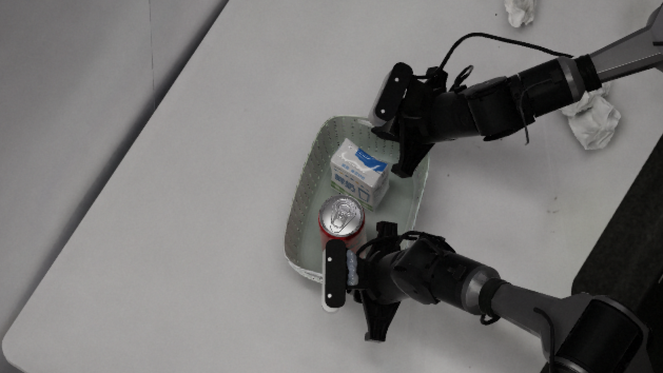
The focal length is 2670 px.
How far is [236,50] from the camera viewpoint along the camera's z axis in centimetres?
345.0

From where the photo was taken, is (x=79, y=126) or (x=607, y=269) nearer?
(x=79, y=126)

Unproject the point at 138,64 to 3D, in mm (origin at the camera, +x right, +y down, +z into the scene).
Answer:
(-235, -148, 3247)

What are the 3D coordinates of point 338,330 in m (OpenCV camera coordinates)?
(0.009, 0.181, 3.353)

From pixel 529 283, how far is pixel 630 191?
33.75 inches

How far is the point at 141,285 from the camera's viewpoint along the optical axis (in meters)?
3.361

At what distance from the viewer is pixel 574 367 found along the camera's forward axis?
2859 mm

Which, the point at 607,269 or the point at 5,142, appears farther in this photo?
the point at 607,269

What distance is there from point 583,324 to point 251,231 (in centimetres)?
63.1

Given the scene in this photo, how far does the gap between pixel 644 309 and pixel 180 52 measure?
37.11 inches

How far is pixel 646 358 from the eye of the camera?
9.538ft

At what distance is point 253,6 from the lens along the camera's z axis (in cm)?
346.7

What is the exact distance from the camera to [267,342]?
3346 mm

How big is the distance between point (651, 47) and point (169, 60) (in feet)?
2.117

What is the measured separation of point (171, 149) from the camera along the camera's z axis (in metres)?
3.411

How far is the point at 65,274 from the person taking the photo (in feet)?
11.029

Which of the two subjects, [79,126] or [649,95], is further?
[649,95]
